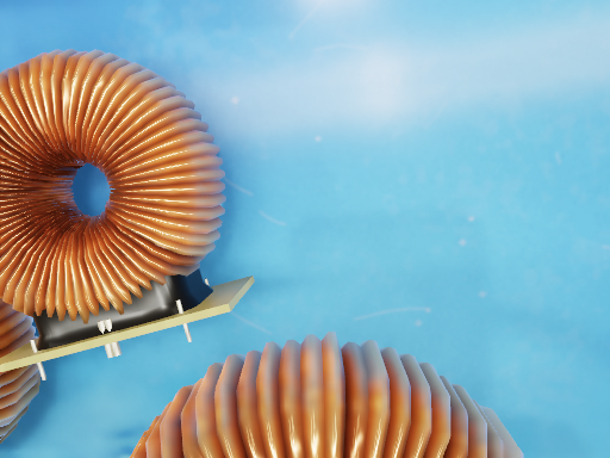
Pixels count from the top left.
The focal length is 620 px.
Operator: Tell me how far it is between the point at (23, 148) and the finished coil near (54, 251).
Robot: Close to 0.8 inches.
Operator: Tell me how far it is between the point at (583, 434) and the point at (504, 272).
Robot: Close to 1.7 inches.
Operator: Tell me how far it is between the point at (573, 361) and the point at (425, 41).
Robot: Close to 3.2 inches.
